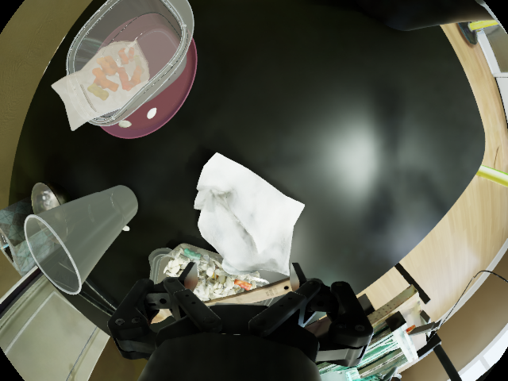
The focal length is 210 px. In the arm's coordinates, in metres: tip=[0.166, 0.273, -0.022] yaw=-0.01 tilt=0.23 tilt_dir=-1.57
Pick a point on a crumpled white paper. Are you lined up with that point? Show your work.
Crumpled white paper: at (250, 243)
Where the gripper would land: (246, 229)
Error right in the image: about 0.004 m
Error up in the image: about -0.036 m
Image right, in the arm's axes = (cos(yaw), sin(yaw)) = (cos(-0.01), sin(-0.01)) = (1.000, -0.010)
Image up, in the arm's axes = (-sin(yaw), cos(yaw)) = (0.010, 1.000)
Move = error right * image right + error up * image up = 0.004 * (1.000, -0.010) + (-0.036) * (0.010, 1.000) = (0.004, -0.036) m
Target = tip + move = (0.166, 0.273) + (0.004, -0.036) = (0.170, 0.237) m
Distance to move = sqrt(0.004^2 + (-0.036)^2) = 0.036 m
Lined up (within 0.02 m)? 0.036 >= 0.02, so no
